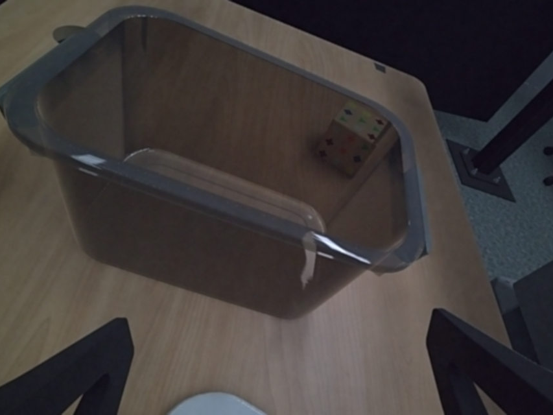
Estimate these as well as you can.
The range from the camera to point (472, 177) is 1.69 m.
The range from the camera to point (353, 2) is 1.34 m.
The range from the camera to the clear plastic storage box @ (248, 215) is 0.18 m.
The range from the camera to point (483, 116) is 1.71 m.
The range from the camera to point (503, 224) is 1.55 m.
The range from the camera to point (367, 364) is 0.30 m.
